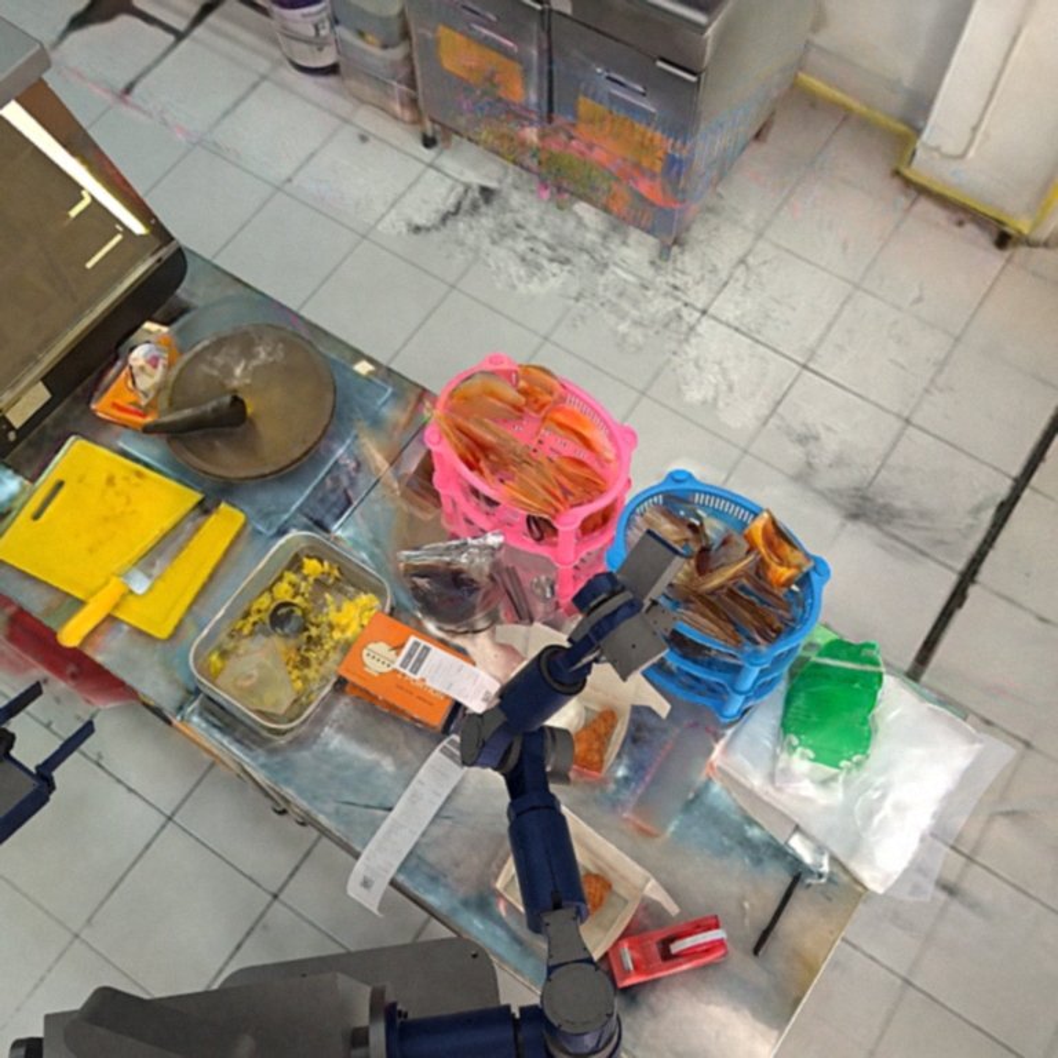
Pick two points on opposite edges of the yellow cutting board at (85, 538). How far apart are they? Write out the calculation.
True size ≈ 24.6 cm
Endpoints: (51, 585), (140, 465)
Size in pixels = sqrt((140 - 51)^2 + (585 - 465)^2) = 149 px
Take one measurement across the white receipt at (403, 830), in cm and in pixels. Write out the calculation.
True size ≈ 28.3 cm
Endpoints: (363, 903), (456, 735)
Size in pixels = sqrt((456 - 363)^2 + (903 - 735)^2) = 192 px
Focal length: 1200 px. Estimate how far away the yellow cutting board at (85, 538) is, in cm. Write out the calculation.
Depth = focal length * true size / size in pixels = 1200 * 24.6 / 149 = 198.1 cm
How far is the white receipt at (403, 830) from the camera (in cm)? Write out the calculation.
Depth = focal length * true size / size in pixels = 1200 * 28.3 / 192 = 176.9 cm
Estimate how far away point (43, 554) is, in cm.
198.3
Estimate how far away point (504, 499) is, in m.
1.617
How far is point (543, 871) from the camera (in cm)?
123.9
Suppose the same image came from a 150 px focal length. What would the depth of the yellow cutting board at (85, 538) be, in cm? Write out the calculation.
Depth = focal length * true size / size in pixels = 150 * 24.6 / 149 = 24.8 cm
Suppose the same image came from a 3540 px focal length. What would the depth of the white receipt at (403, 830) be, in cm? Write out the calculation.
Depth = focal length * true size / size in pixels = 3540 * 28.3 / 192 = 521.8 cm
